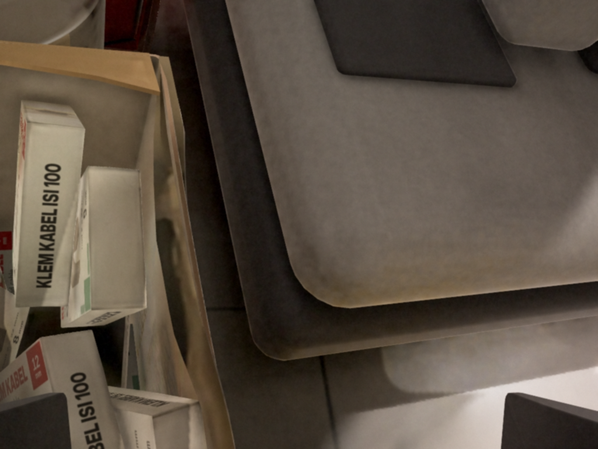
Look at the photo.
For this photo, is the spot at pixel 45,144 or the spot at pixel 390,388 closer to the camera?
The spot at pixel 45,144.
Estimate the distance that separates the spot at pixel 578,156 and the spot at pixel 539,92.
2.3in.
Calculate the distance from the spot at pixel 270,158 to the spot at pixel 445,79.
5.3in.
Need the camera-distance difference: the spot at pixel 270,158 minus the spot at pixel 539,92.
-2.3in.
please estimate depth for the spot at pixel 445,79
16.3in.
